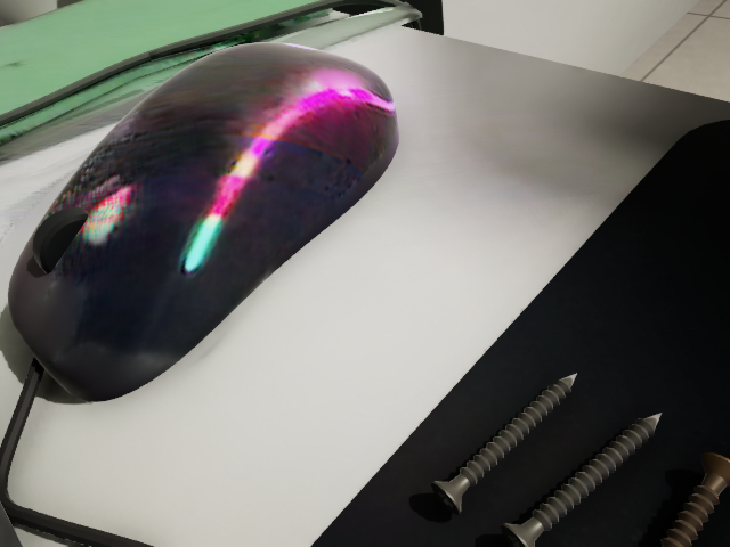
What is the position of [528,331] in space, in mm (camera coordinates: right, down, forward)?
(36, 13, 126)

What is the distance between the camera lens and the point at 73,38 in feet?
0.994

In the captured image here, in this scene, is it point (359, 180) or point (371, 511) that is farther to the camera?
point (359, 180)

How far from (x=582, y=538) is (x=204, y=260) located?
0.322ft

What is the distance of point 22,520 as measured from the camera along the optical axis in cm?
11.3

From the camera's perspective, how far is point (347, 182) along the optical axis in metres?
0.163

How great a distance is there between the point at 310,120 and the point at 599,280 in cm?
8.3

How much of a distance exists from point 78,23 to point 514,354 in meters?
0.326

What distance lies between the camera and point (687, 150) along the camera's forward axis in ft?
0.516

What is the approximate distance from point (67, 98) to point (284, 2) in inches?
4.55

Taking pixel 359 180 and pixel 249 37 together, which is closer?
pixel 359 180

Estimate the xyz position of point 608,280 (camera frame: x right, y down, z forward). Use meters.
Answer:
(0.056, 0.002, 0.132)

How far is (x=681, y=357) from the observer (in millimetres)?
116

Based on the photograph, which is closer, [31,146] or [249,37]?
[31,146]

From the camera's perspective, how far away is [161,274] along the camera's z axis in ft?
0.423

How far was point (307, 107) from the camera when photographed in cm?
14.7

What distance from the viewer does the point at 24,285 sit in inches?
5.45
